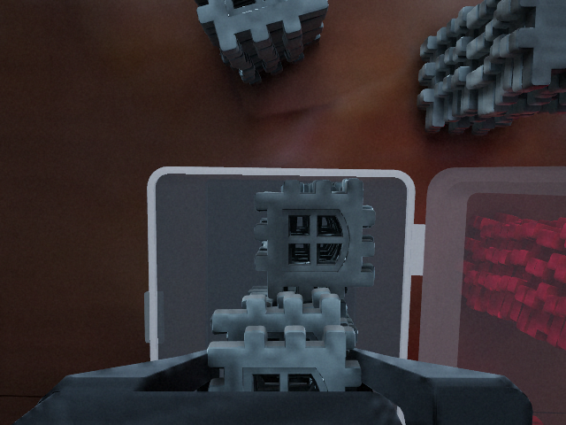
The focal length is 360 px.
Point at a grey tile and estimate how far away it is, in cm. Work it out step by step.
Position in the image: (286, 203)
Edge pixels: (255, 239), (370, 239)
Apparent size = 370 - 255 = 115 px
True size ≈ 5.2 cm
Distance from the camera = focal length × true size / apparent size = 360 × 5.2 / 115 = 16.3 cm
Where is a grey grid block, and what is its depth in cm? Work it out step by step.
Position in the image: (271, 353)
Edge pixels: (208, 358), (345, 358)
Apparent size = 345 - 208 = 137 px
True size ≈ 4.8 cm
Distance from the camera = focal length × true size / apparent size = 360 × 4.8 / 137 = 12.6 cm
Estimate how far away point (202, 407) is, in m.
0.07
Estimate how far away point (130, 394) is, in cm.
7.1
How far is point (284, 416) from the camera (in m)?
0.07
